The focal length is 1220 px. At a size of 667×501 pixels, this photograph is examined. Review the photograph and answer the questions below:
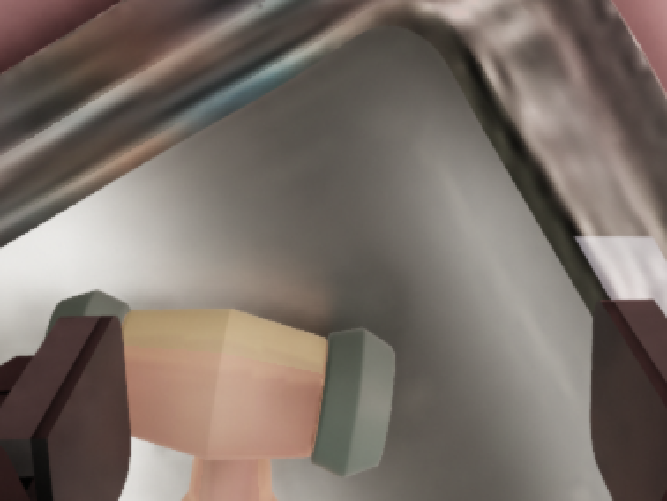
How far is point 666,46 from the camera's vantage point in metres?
0.23

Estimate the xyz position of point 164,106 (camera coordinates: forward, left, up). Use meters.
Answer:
(0.221, 0.030, 0.026)

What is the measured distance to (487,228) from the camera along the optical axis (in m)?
0.23

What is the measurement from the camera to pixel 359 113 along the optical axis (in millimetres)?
227

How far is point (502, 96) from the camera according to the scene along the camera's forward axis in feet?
0.73

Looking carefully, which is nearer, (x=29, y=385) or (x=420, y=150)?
(x=29, y=385)

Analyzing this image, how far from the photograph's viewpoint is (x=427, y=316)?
0.24 m

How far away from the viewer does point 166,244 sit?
0.23 meters

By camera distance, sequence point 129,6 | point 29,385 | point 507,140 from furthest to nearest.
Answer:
1. point 507,140
2. point 129,6
3. point 29,385

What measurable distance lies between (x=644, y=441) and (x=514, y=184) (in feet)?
0.35

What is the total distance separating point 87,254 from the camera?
9.28 inches

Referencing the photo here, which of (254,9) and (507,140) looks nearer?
(254,9)

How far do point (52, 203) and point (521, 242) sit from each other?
89 millimetres

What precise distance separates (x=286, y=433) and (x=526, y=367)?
5.3 cm

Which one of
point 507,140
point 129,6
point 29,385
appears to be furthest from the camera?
point 507,140

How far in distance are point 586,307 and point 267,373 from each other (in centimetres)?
6.5

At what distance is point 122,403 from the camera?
156 millimetres

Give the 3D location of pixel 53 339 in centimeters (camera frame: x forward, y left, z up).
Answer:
(14.4, 3.2, -1.0)

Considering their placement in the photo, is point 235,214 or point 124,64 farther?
point 235,214

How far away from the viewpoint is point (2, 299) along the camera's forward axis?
0.24 metres

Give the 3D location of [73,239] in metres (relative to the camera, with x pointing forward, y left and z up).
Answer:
(0.235, 0.049, 0.002)
